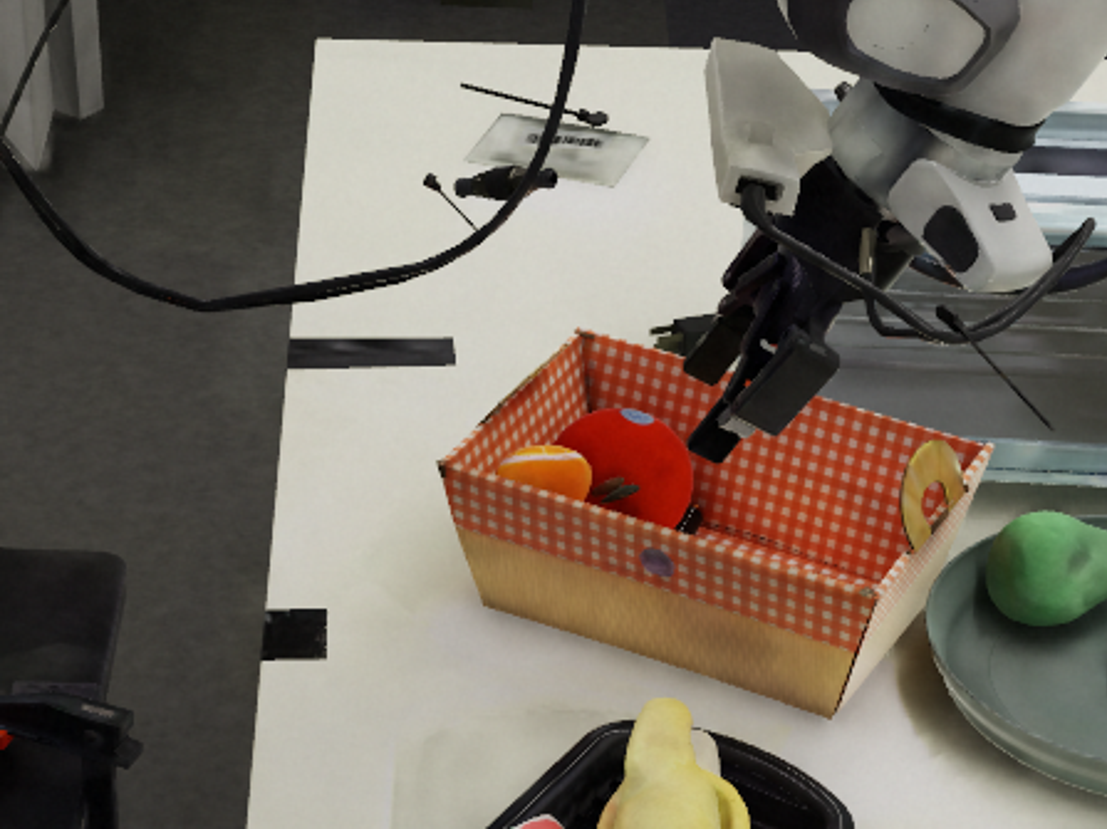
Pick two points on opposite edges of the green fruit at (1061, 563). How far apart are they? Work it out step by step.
Real size ~ 6.5 cm
Endpoints: (1037, 625), (1079, 520)
Size in pixels = sqrt((1079 - 1037)**2 + (625 - 520)**2) = 113 px
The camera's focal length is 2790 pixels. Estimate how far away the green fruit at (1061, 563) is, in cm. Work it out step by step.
Depth = focal length * real size / size in pixels = 2790 * 6.5 / 113 = 160.5 cm
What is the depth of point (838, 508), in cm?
162.9
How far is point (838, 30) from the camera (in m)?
1.282
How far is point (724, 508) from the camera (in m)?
1.661
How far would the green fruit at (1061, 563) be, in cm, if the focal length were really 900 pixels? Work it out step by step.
Depth = focal length * real size / size in pixels = 900 * 6.5 / 113 = 51.8 cm
